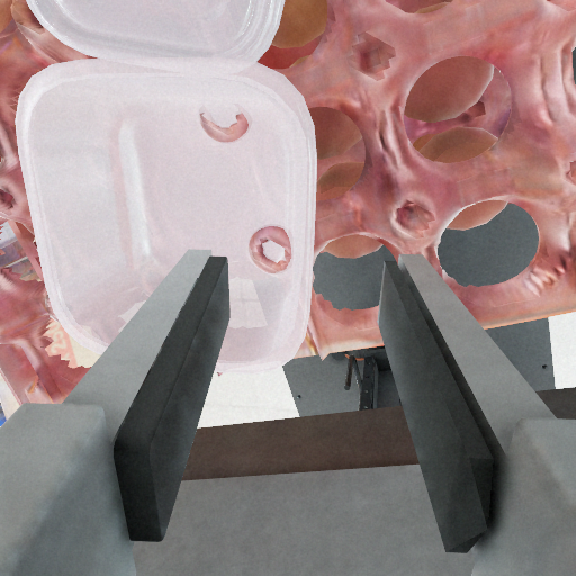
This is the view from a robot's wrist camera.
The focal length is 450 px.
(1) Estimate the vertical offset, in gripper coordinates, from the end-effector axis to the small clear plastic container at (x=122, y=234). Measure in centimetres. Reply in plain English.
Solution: The up/down offset of the small clear plastic container at (x=122, y=234) from the tool axis, in the gripper's own frame, is 1.4 cm down.
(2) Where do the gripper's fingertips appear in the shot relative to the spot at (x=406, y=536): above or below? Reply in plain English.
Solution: In the shot, the gripper's fingertips are above the spot at (x=406, y=536).
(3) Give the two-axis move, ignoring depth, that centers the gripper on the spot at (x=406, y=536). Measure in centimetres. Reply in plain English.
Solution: Correction is 4.7 cm to the right and 14.7 cm down.
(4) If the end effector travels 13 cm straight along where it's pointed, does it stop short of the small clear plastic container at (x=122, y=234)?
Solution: No.
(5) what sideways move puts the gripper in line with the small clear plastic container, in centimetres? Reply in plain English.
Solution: Roughly 6.1 cm to the left.
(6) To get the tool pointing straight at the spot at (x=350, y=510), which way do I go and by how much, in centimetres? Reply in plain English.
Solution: The offset is 2.5 cm to the right and 15.5 cm down.
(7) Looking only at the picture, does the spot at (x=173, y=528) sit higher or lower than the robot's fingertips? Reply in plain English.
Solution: The spot at (x=173, y=528) is lower in the picture.
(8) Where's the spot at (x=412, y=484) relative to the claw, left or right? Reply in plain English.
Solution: For the spot at (x=412, y=484), it's right.
